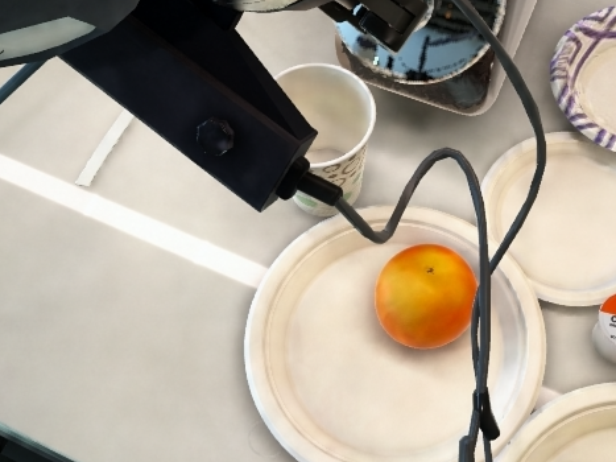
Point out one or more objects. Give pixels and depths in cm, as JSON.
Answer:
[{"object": "orange", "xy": [413, 292], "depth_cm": 69.1}, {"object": "white strip", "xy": [122, 127], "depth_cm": 83.5}]

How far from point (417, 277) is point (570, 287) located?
0.13 meters

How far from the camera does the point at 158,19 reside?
0.39 metres

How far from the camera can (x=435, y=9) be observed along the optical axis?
0.67m

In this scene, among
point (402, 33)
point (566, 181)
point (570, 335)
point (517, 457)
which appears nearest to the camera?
point (402, 33)

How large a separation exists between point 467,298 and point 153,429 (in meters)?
0.25

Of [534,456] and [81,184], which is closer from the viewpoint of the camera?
[534,456]

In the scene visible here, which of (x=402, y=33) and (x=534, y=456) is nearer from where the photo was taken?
(x=402, y=33)

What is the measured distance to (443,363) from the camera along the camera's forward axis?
28.28 inches

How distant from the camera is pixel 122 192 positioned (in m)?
0.81

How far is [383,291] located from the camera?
0.70m

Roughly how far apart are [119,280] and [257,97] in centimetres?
42.3

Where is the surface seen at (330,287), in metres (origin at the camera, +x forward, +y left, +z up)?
(0.753, -0.018, -0.044)

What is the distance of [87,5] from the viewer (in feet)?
0.94

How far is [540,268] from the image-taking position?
2.443ft

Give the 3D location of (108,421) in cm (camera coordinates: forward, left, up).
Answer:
(73.1, 14.8, -14.2)

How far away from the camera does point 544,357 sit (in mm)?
698

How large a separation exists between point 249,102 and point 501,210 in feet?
1.39
